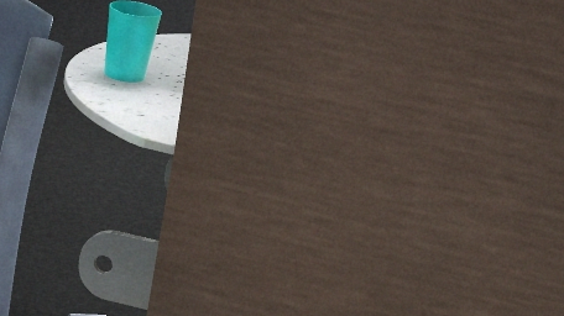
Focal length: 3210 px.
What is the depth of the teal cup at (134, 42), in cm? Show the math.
Actual size ≈ 4.2 cm
Edges: (107, 36), (151, 47)
Size in the image = √((151 − 107)² + (47 − 36)²) = 45 px
Depth = focal length × actual size ÷ size in the image = 3210 × 4.2 ÷ 45 = 299.6 cm
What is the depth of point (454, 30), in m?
2.726
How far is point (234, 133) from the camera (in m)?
2.796
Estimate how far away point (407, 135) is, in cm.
276.2
